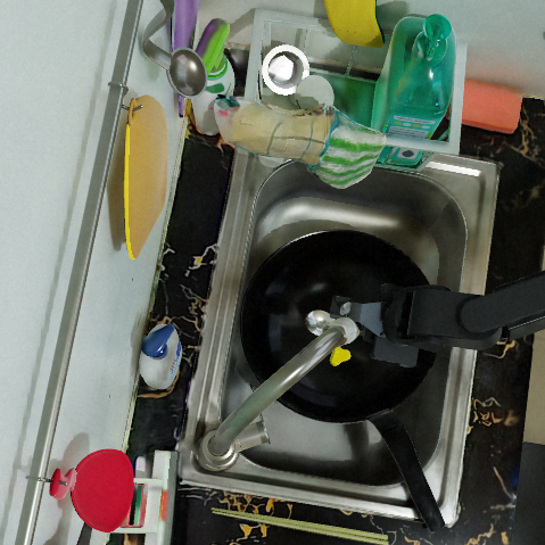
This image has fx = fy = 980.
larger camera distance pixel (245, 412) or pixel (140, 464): pixel (140, 464)
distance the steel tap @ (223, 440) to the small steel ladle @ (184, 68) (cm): 41
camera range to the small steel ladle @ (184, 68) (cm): 102
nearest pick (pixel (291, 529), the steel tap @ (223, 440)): steel tap @ (223, 440)
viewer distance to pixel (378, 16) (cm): 133
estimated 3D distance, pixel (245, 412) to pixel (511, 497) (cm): 49
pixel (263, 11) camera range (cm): 135
